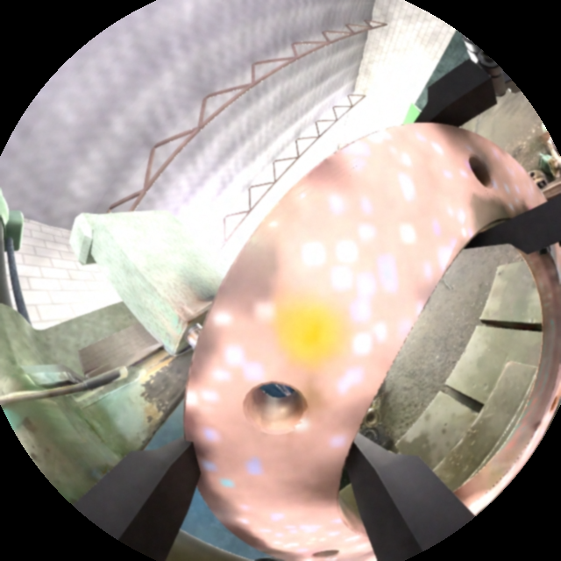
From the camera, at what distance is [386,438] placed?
3.474 feet

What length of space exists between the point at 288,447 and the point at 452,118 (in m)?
0.129

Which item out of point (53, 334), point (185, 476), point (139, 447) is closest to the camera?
point (185, 476)

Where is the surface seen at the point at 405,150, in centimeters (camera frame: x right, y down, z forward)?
(3.9, -4.0, 4.9)

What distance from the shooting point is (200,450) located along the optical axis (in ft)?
0.146

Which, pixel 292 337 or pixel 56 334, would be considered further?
pixel 56 334

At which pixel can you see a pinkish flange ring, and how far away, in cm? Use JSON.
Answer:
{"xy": [424, 184], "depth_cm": 4.8}

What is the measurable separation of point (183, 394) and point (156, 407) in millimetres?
107

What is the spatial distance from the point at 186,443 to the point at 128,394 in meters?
0.592

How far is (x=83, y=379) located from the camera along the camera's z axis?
0.332m

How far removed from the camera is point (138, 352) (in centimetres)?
51.8

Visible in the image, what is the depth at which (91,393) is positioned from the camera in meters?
0.328

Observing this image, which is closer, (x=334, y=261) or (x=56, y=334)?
(x=334, y=261)

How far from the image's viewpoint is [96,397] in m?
0.331

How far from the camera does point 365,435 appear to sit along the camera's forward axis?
3.627ft

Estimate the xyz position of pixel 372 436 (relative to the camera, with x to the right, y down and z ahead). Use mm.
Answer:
(633, 1065, 1074)

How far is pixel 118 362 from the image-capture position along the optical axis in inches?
17.31

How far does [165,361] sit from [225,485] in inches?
26.70
